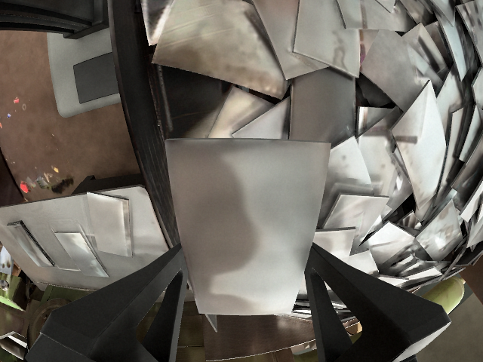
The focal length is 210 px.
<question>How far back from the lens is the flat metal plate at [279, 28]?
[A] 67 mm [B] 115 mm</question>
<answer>B</answer>
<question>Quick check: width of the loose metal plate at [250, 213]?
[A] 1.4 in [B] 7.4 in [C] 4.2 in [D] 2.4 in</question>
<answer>D</answer>
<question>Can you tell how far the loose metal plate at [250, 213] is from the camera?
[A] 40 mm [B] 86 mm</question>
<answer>B</answer>
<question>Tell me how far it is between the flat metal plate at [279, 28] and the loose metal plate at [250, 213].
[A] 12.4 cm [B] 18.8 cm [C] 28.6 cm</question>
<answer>A</answer>
